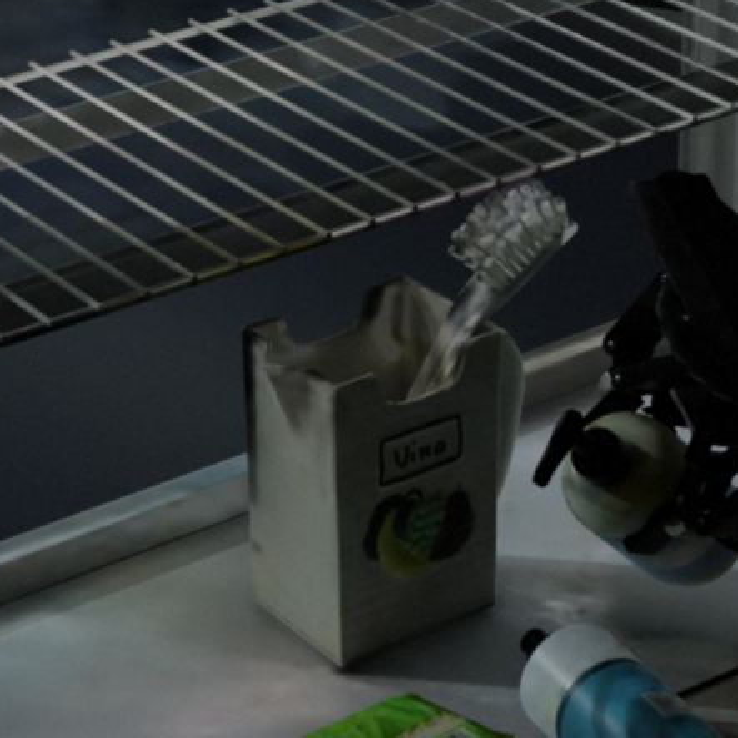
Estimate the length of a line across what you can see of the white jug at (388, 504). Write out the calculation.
Physical size ≈ 20.4 cm
Opposite edges: (379, 281), (395, 644)
Size in the image = √((395 − 379)² + (644 − 281)²) = 363 px
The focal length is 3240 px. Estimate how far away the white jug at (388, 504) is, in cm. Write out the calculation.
Depth = focal length × physical size / size in the image = 3240 × 20.4 / 363 = 182.1 cm
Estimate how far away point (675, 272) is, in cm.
154.1
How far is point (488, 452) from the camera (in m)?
1.802
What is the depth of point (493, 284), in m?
1.759
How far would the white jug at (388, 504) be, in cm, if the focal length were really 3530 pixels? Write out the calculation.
Depth = focal length × physical size / size in the image = 3530 × 20.4 / 363 = 198.4 cm
